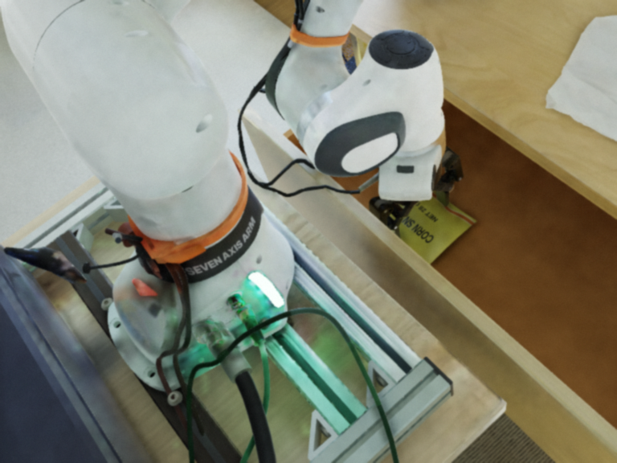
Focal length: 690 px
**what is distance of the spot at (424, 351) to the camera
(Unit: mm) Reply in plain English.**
Seen from the camera, the spot at (424, 351) lies at a depth of 749 mm.

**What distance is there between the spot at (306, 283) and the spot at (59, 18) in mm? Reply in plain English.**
Straight-line distance, the spot at (306, 283) to the spot at (59, 18): 404 mm.

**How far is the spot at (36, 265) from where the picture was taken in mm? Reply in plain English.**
Along the camera's viewing axis, the spot at (36, 265) is 812 mm out.

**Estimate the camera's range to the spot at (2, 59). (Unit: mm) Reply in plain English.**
The spot at (2, 59) is at a depth of 2335 mm.

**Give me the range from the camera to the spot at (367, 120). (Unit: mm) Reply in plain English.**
From the lens, the spot at (367, 120) is about 752 mm away.

